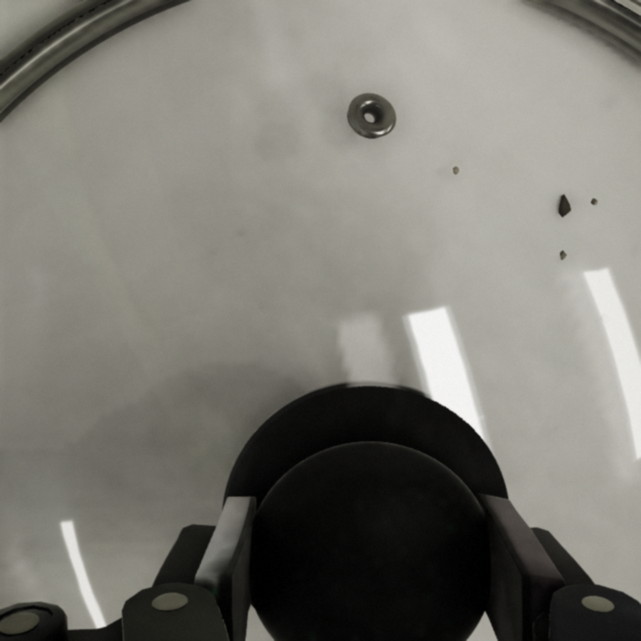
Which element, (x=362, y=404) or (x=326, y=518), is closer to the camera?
(x=326, y=518)

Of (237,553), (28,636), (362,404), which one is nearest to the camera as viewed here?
(28,636)

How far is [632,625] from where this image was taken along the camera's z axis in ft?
0.32

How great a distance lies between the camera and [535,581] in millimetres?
110

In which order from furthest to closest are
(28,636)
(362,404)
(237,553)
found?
(362,404) > (237,553) > (28,636)

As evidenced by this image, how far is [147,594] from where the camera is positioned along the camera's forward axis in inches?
4.09

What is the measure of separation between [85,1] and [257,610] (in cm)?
12.8

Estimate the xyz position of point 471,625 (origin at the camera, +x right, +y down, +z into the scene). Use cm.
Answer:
(2.7, 5.4, 13.3)

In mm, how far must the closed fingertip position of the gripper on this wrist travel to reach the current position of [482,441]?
30

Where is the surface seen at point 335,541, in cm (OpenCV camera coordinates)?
(0.3, 3.7, 12.7)

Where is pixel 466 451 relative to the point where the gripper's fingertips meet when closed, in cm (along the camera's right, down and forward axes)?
(2.1, -1.6, 0.0)

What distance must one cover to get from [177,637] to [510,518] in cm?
6.4

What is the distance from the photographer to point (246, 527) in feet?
0.42

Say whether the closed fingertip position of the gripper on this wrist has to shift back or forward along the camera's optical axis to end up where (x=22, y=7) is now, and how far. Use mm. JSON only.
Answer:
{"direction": "forward", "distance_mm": 19}

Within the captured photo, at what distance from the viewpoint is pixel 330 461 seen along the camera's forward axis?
0.431 ft

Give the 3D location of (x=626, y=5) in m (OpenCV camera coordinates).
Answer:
(0.065, -0.067, 0.159)

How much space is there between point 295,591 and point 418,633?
0.89 inches

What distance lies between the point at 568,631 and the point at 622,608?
1.1 centimetres

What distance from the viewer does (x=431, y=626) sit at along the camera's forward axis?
129 millimetres

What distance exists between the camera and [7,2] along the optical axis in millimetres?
168

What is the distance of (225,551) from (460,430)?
56 millimetres

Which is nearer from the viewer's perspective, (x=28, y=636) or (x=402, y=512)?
(x=28, y=636)

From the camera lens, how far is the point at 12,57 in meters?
0.16

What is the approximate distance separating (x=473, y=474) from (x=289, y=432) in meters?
0.04

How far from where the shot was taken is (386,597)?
0.13 meters

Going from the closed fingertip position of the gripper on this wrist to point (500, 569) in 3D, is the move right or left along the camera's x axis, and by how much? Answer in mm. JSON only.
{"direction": "right", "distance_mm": 22}
